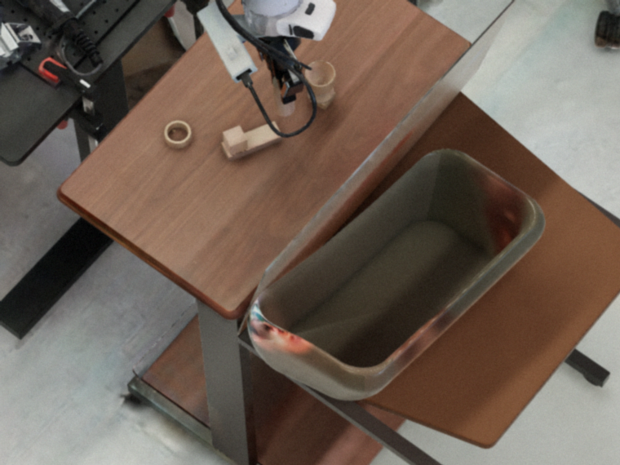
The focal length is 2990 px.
In this image, is the tub at (420, 263) narrower than 0.3 meters? (yes/no)
Answer:
Yes.
What is the distance between the camera and the small wooden cube at (238, 142), in m?
Answer:
4.51 meters.
Can you estimate how long the tub at (420, 263) is, in m?
Answer:
0.44 meters.
If you measured straight from the small wooden cube at (238, 142) to the tub at (420, 263) with a ruler, what would you get, in m?
Answer:
0.35 meters.
